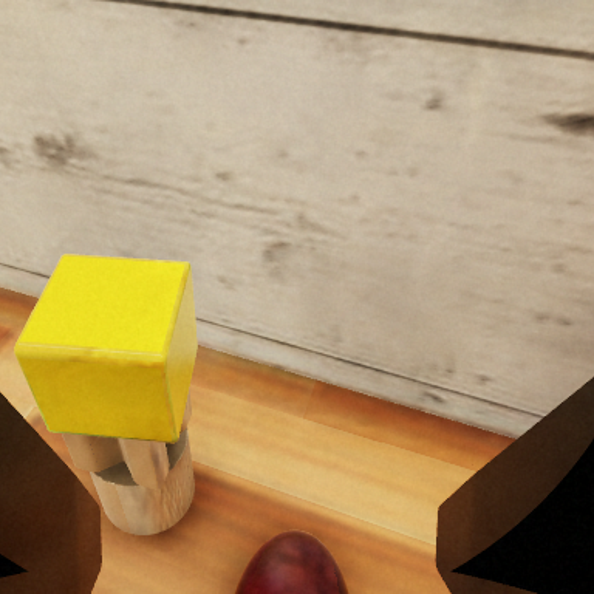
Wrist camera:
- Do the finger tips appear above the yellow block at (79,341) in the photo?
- No
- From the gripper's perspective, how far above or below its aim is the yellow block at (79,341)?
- Up 3.4 cm
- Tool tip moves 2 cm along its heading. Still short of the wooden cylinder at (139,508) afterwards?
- Yes
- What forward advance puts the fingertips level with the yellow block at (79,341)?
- 0.8 cm
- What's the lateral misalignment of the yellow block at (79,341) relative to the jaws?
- Left 3.5 cm
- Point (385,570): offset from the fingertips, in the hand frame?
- Right 3.6 cm, down 4.0 cm, forward 5.1 cm
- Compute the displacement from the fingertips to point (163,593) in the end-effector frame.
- Left 2.6 cm, down 4.4 cm, forward 4.6 cm
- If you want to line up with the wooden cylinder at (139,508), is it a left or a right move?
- Left
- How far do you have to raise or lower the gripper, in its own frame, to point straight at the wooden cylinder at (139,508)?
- Down 1.9 cm
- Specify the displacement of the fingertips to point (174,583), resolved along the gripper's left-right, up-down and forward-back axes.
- Left 2.3 cm, down 4.2 cm, forward 4.8 cm
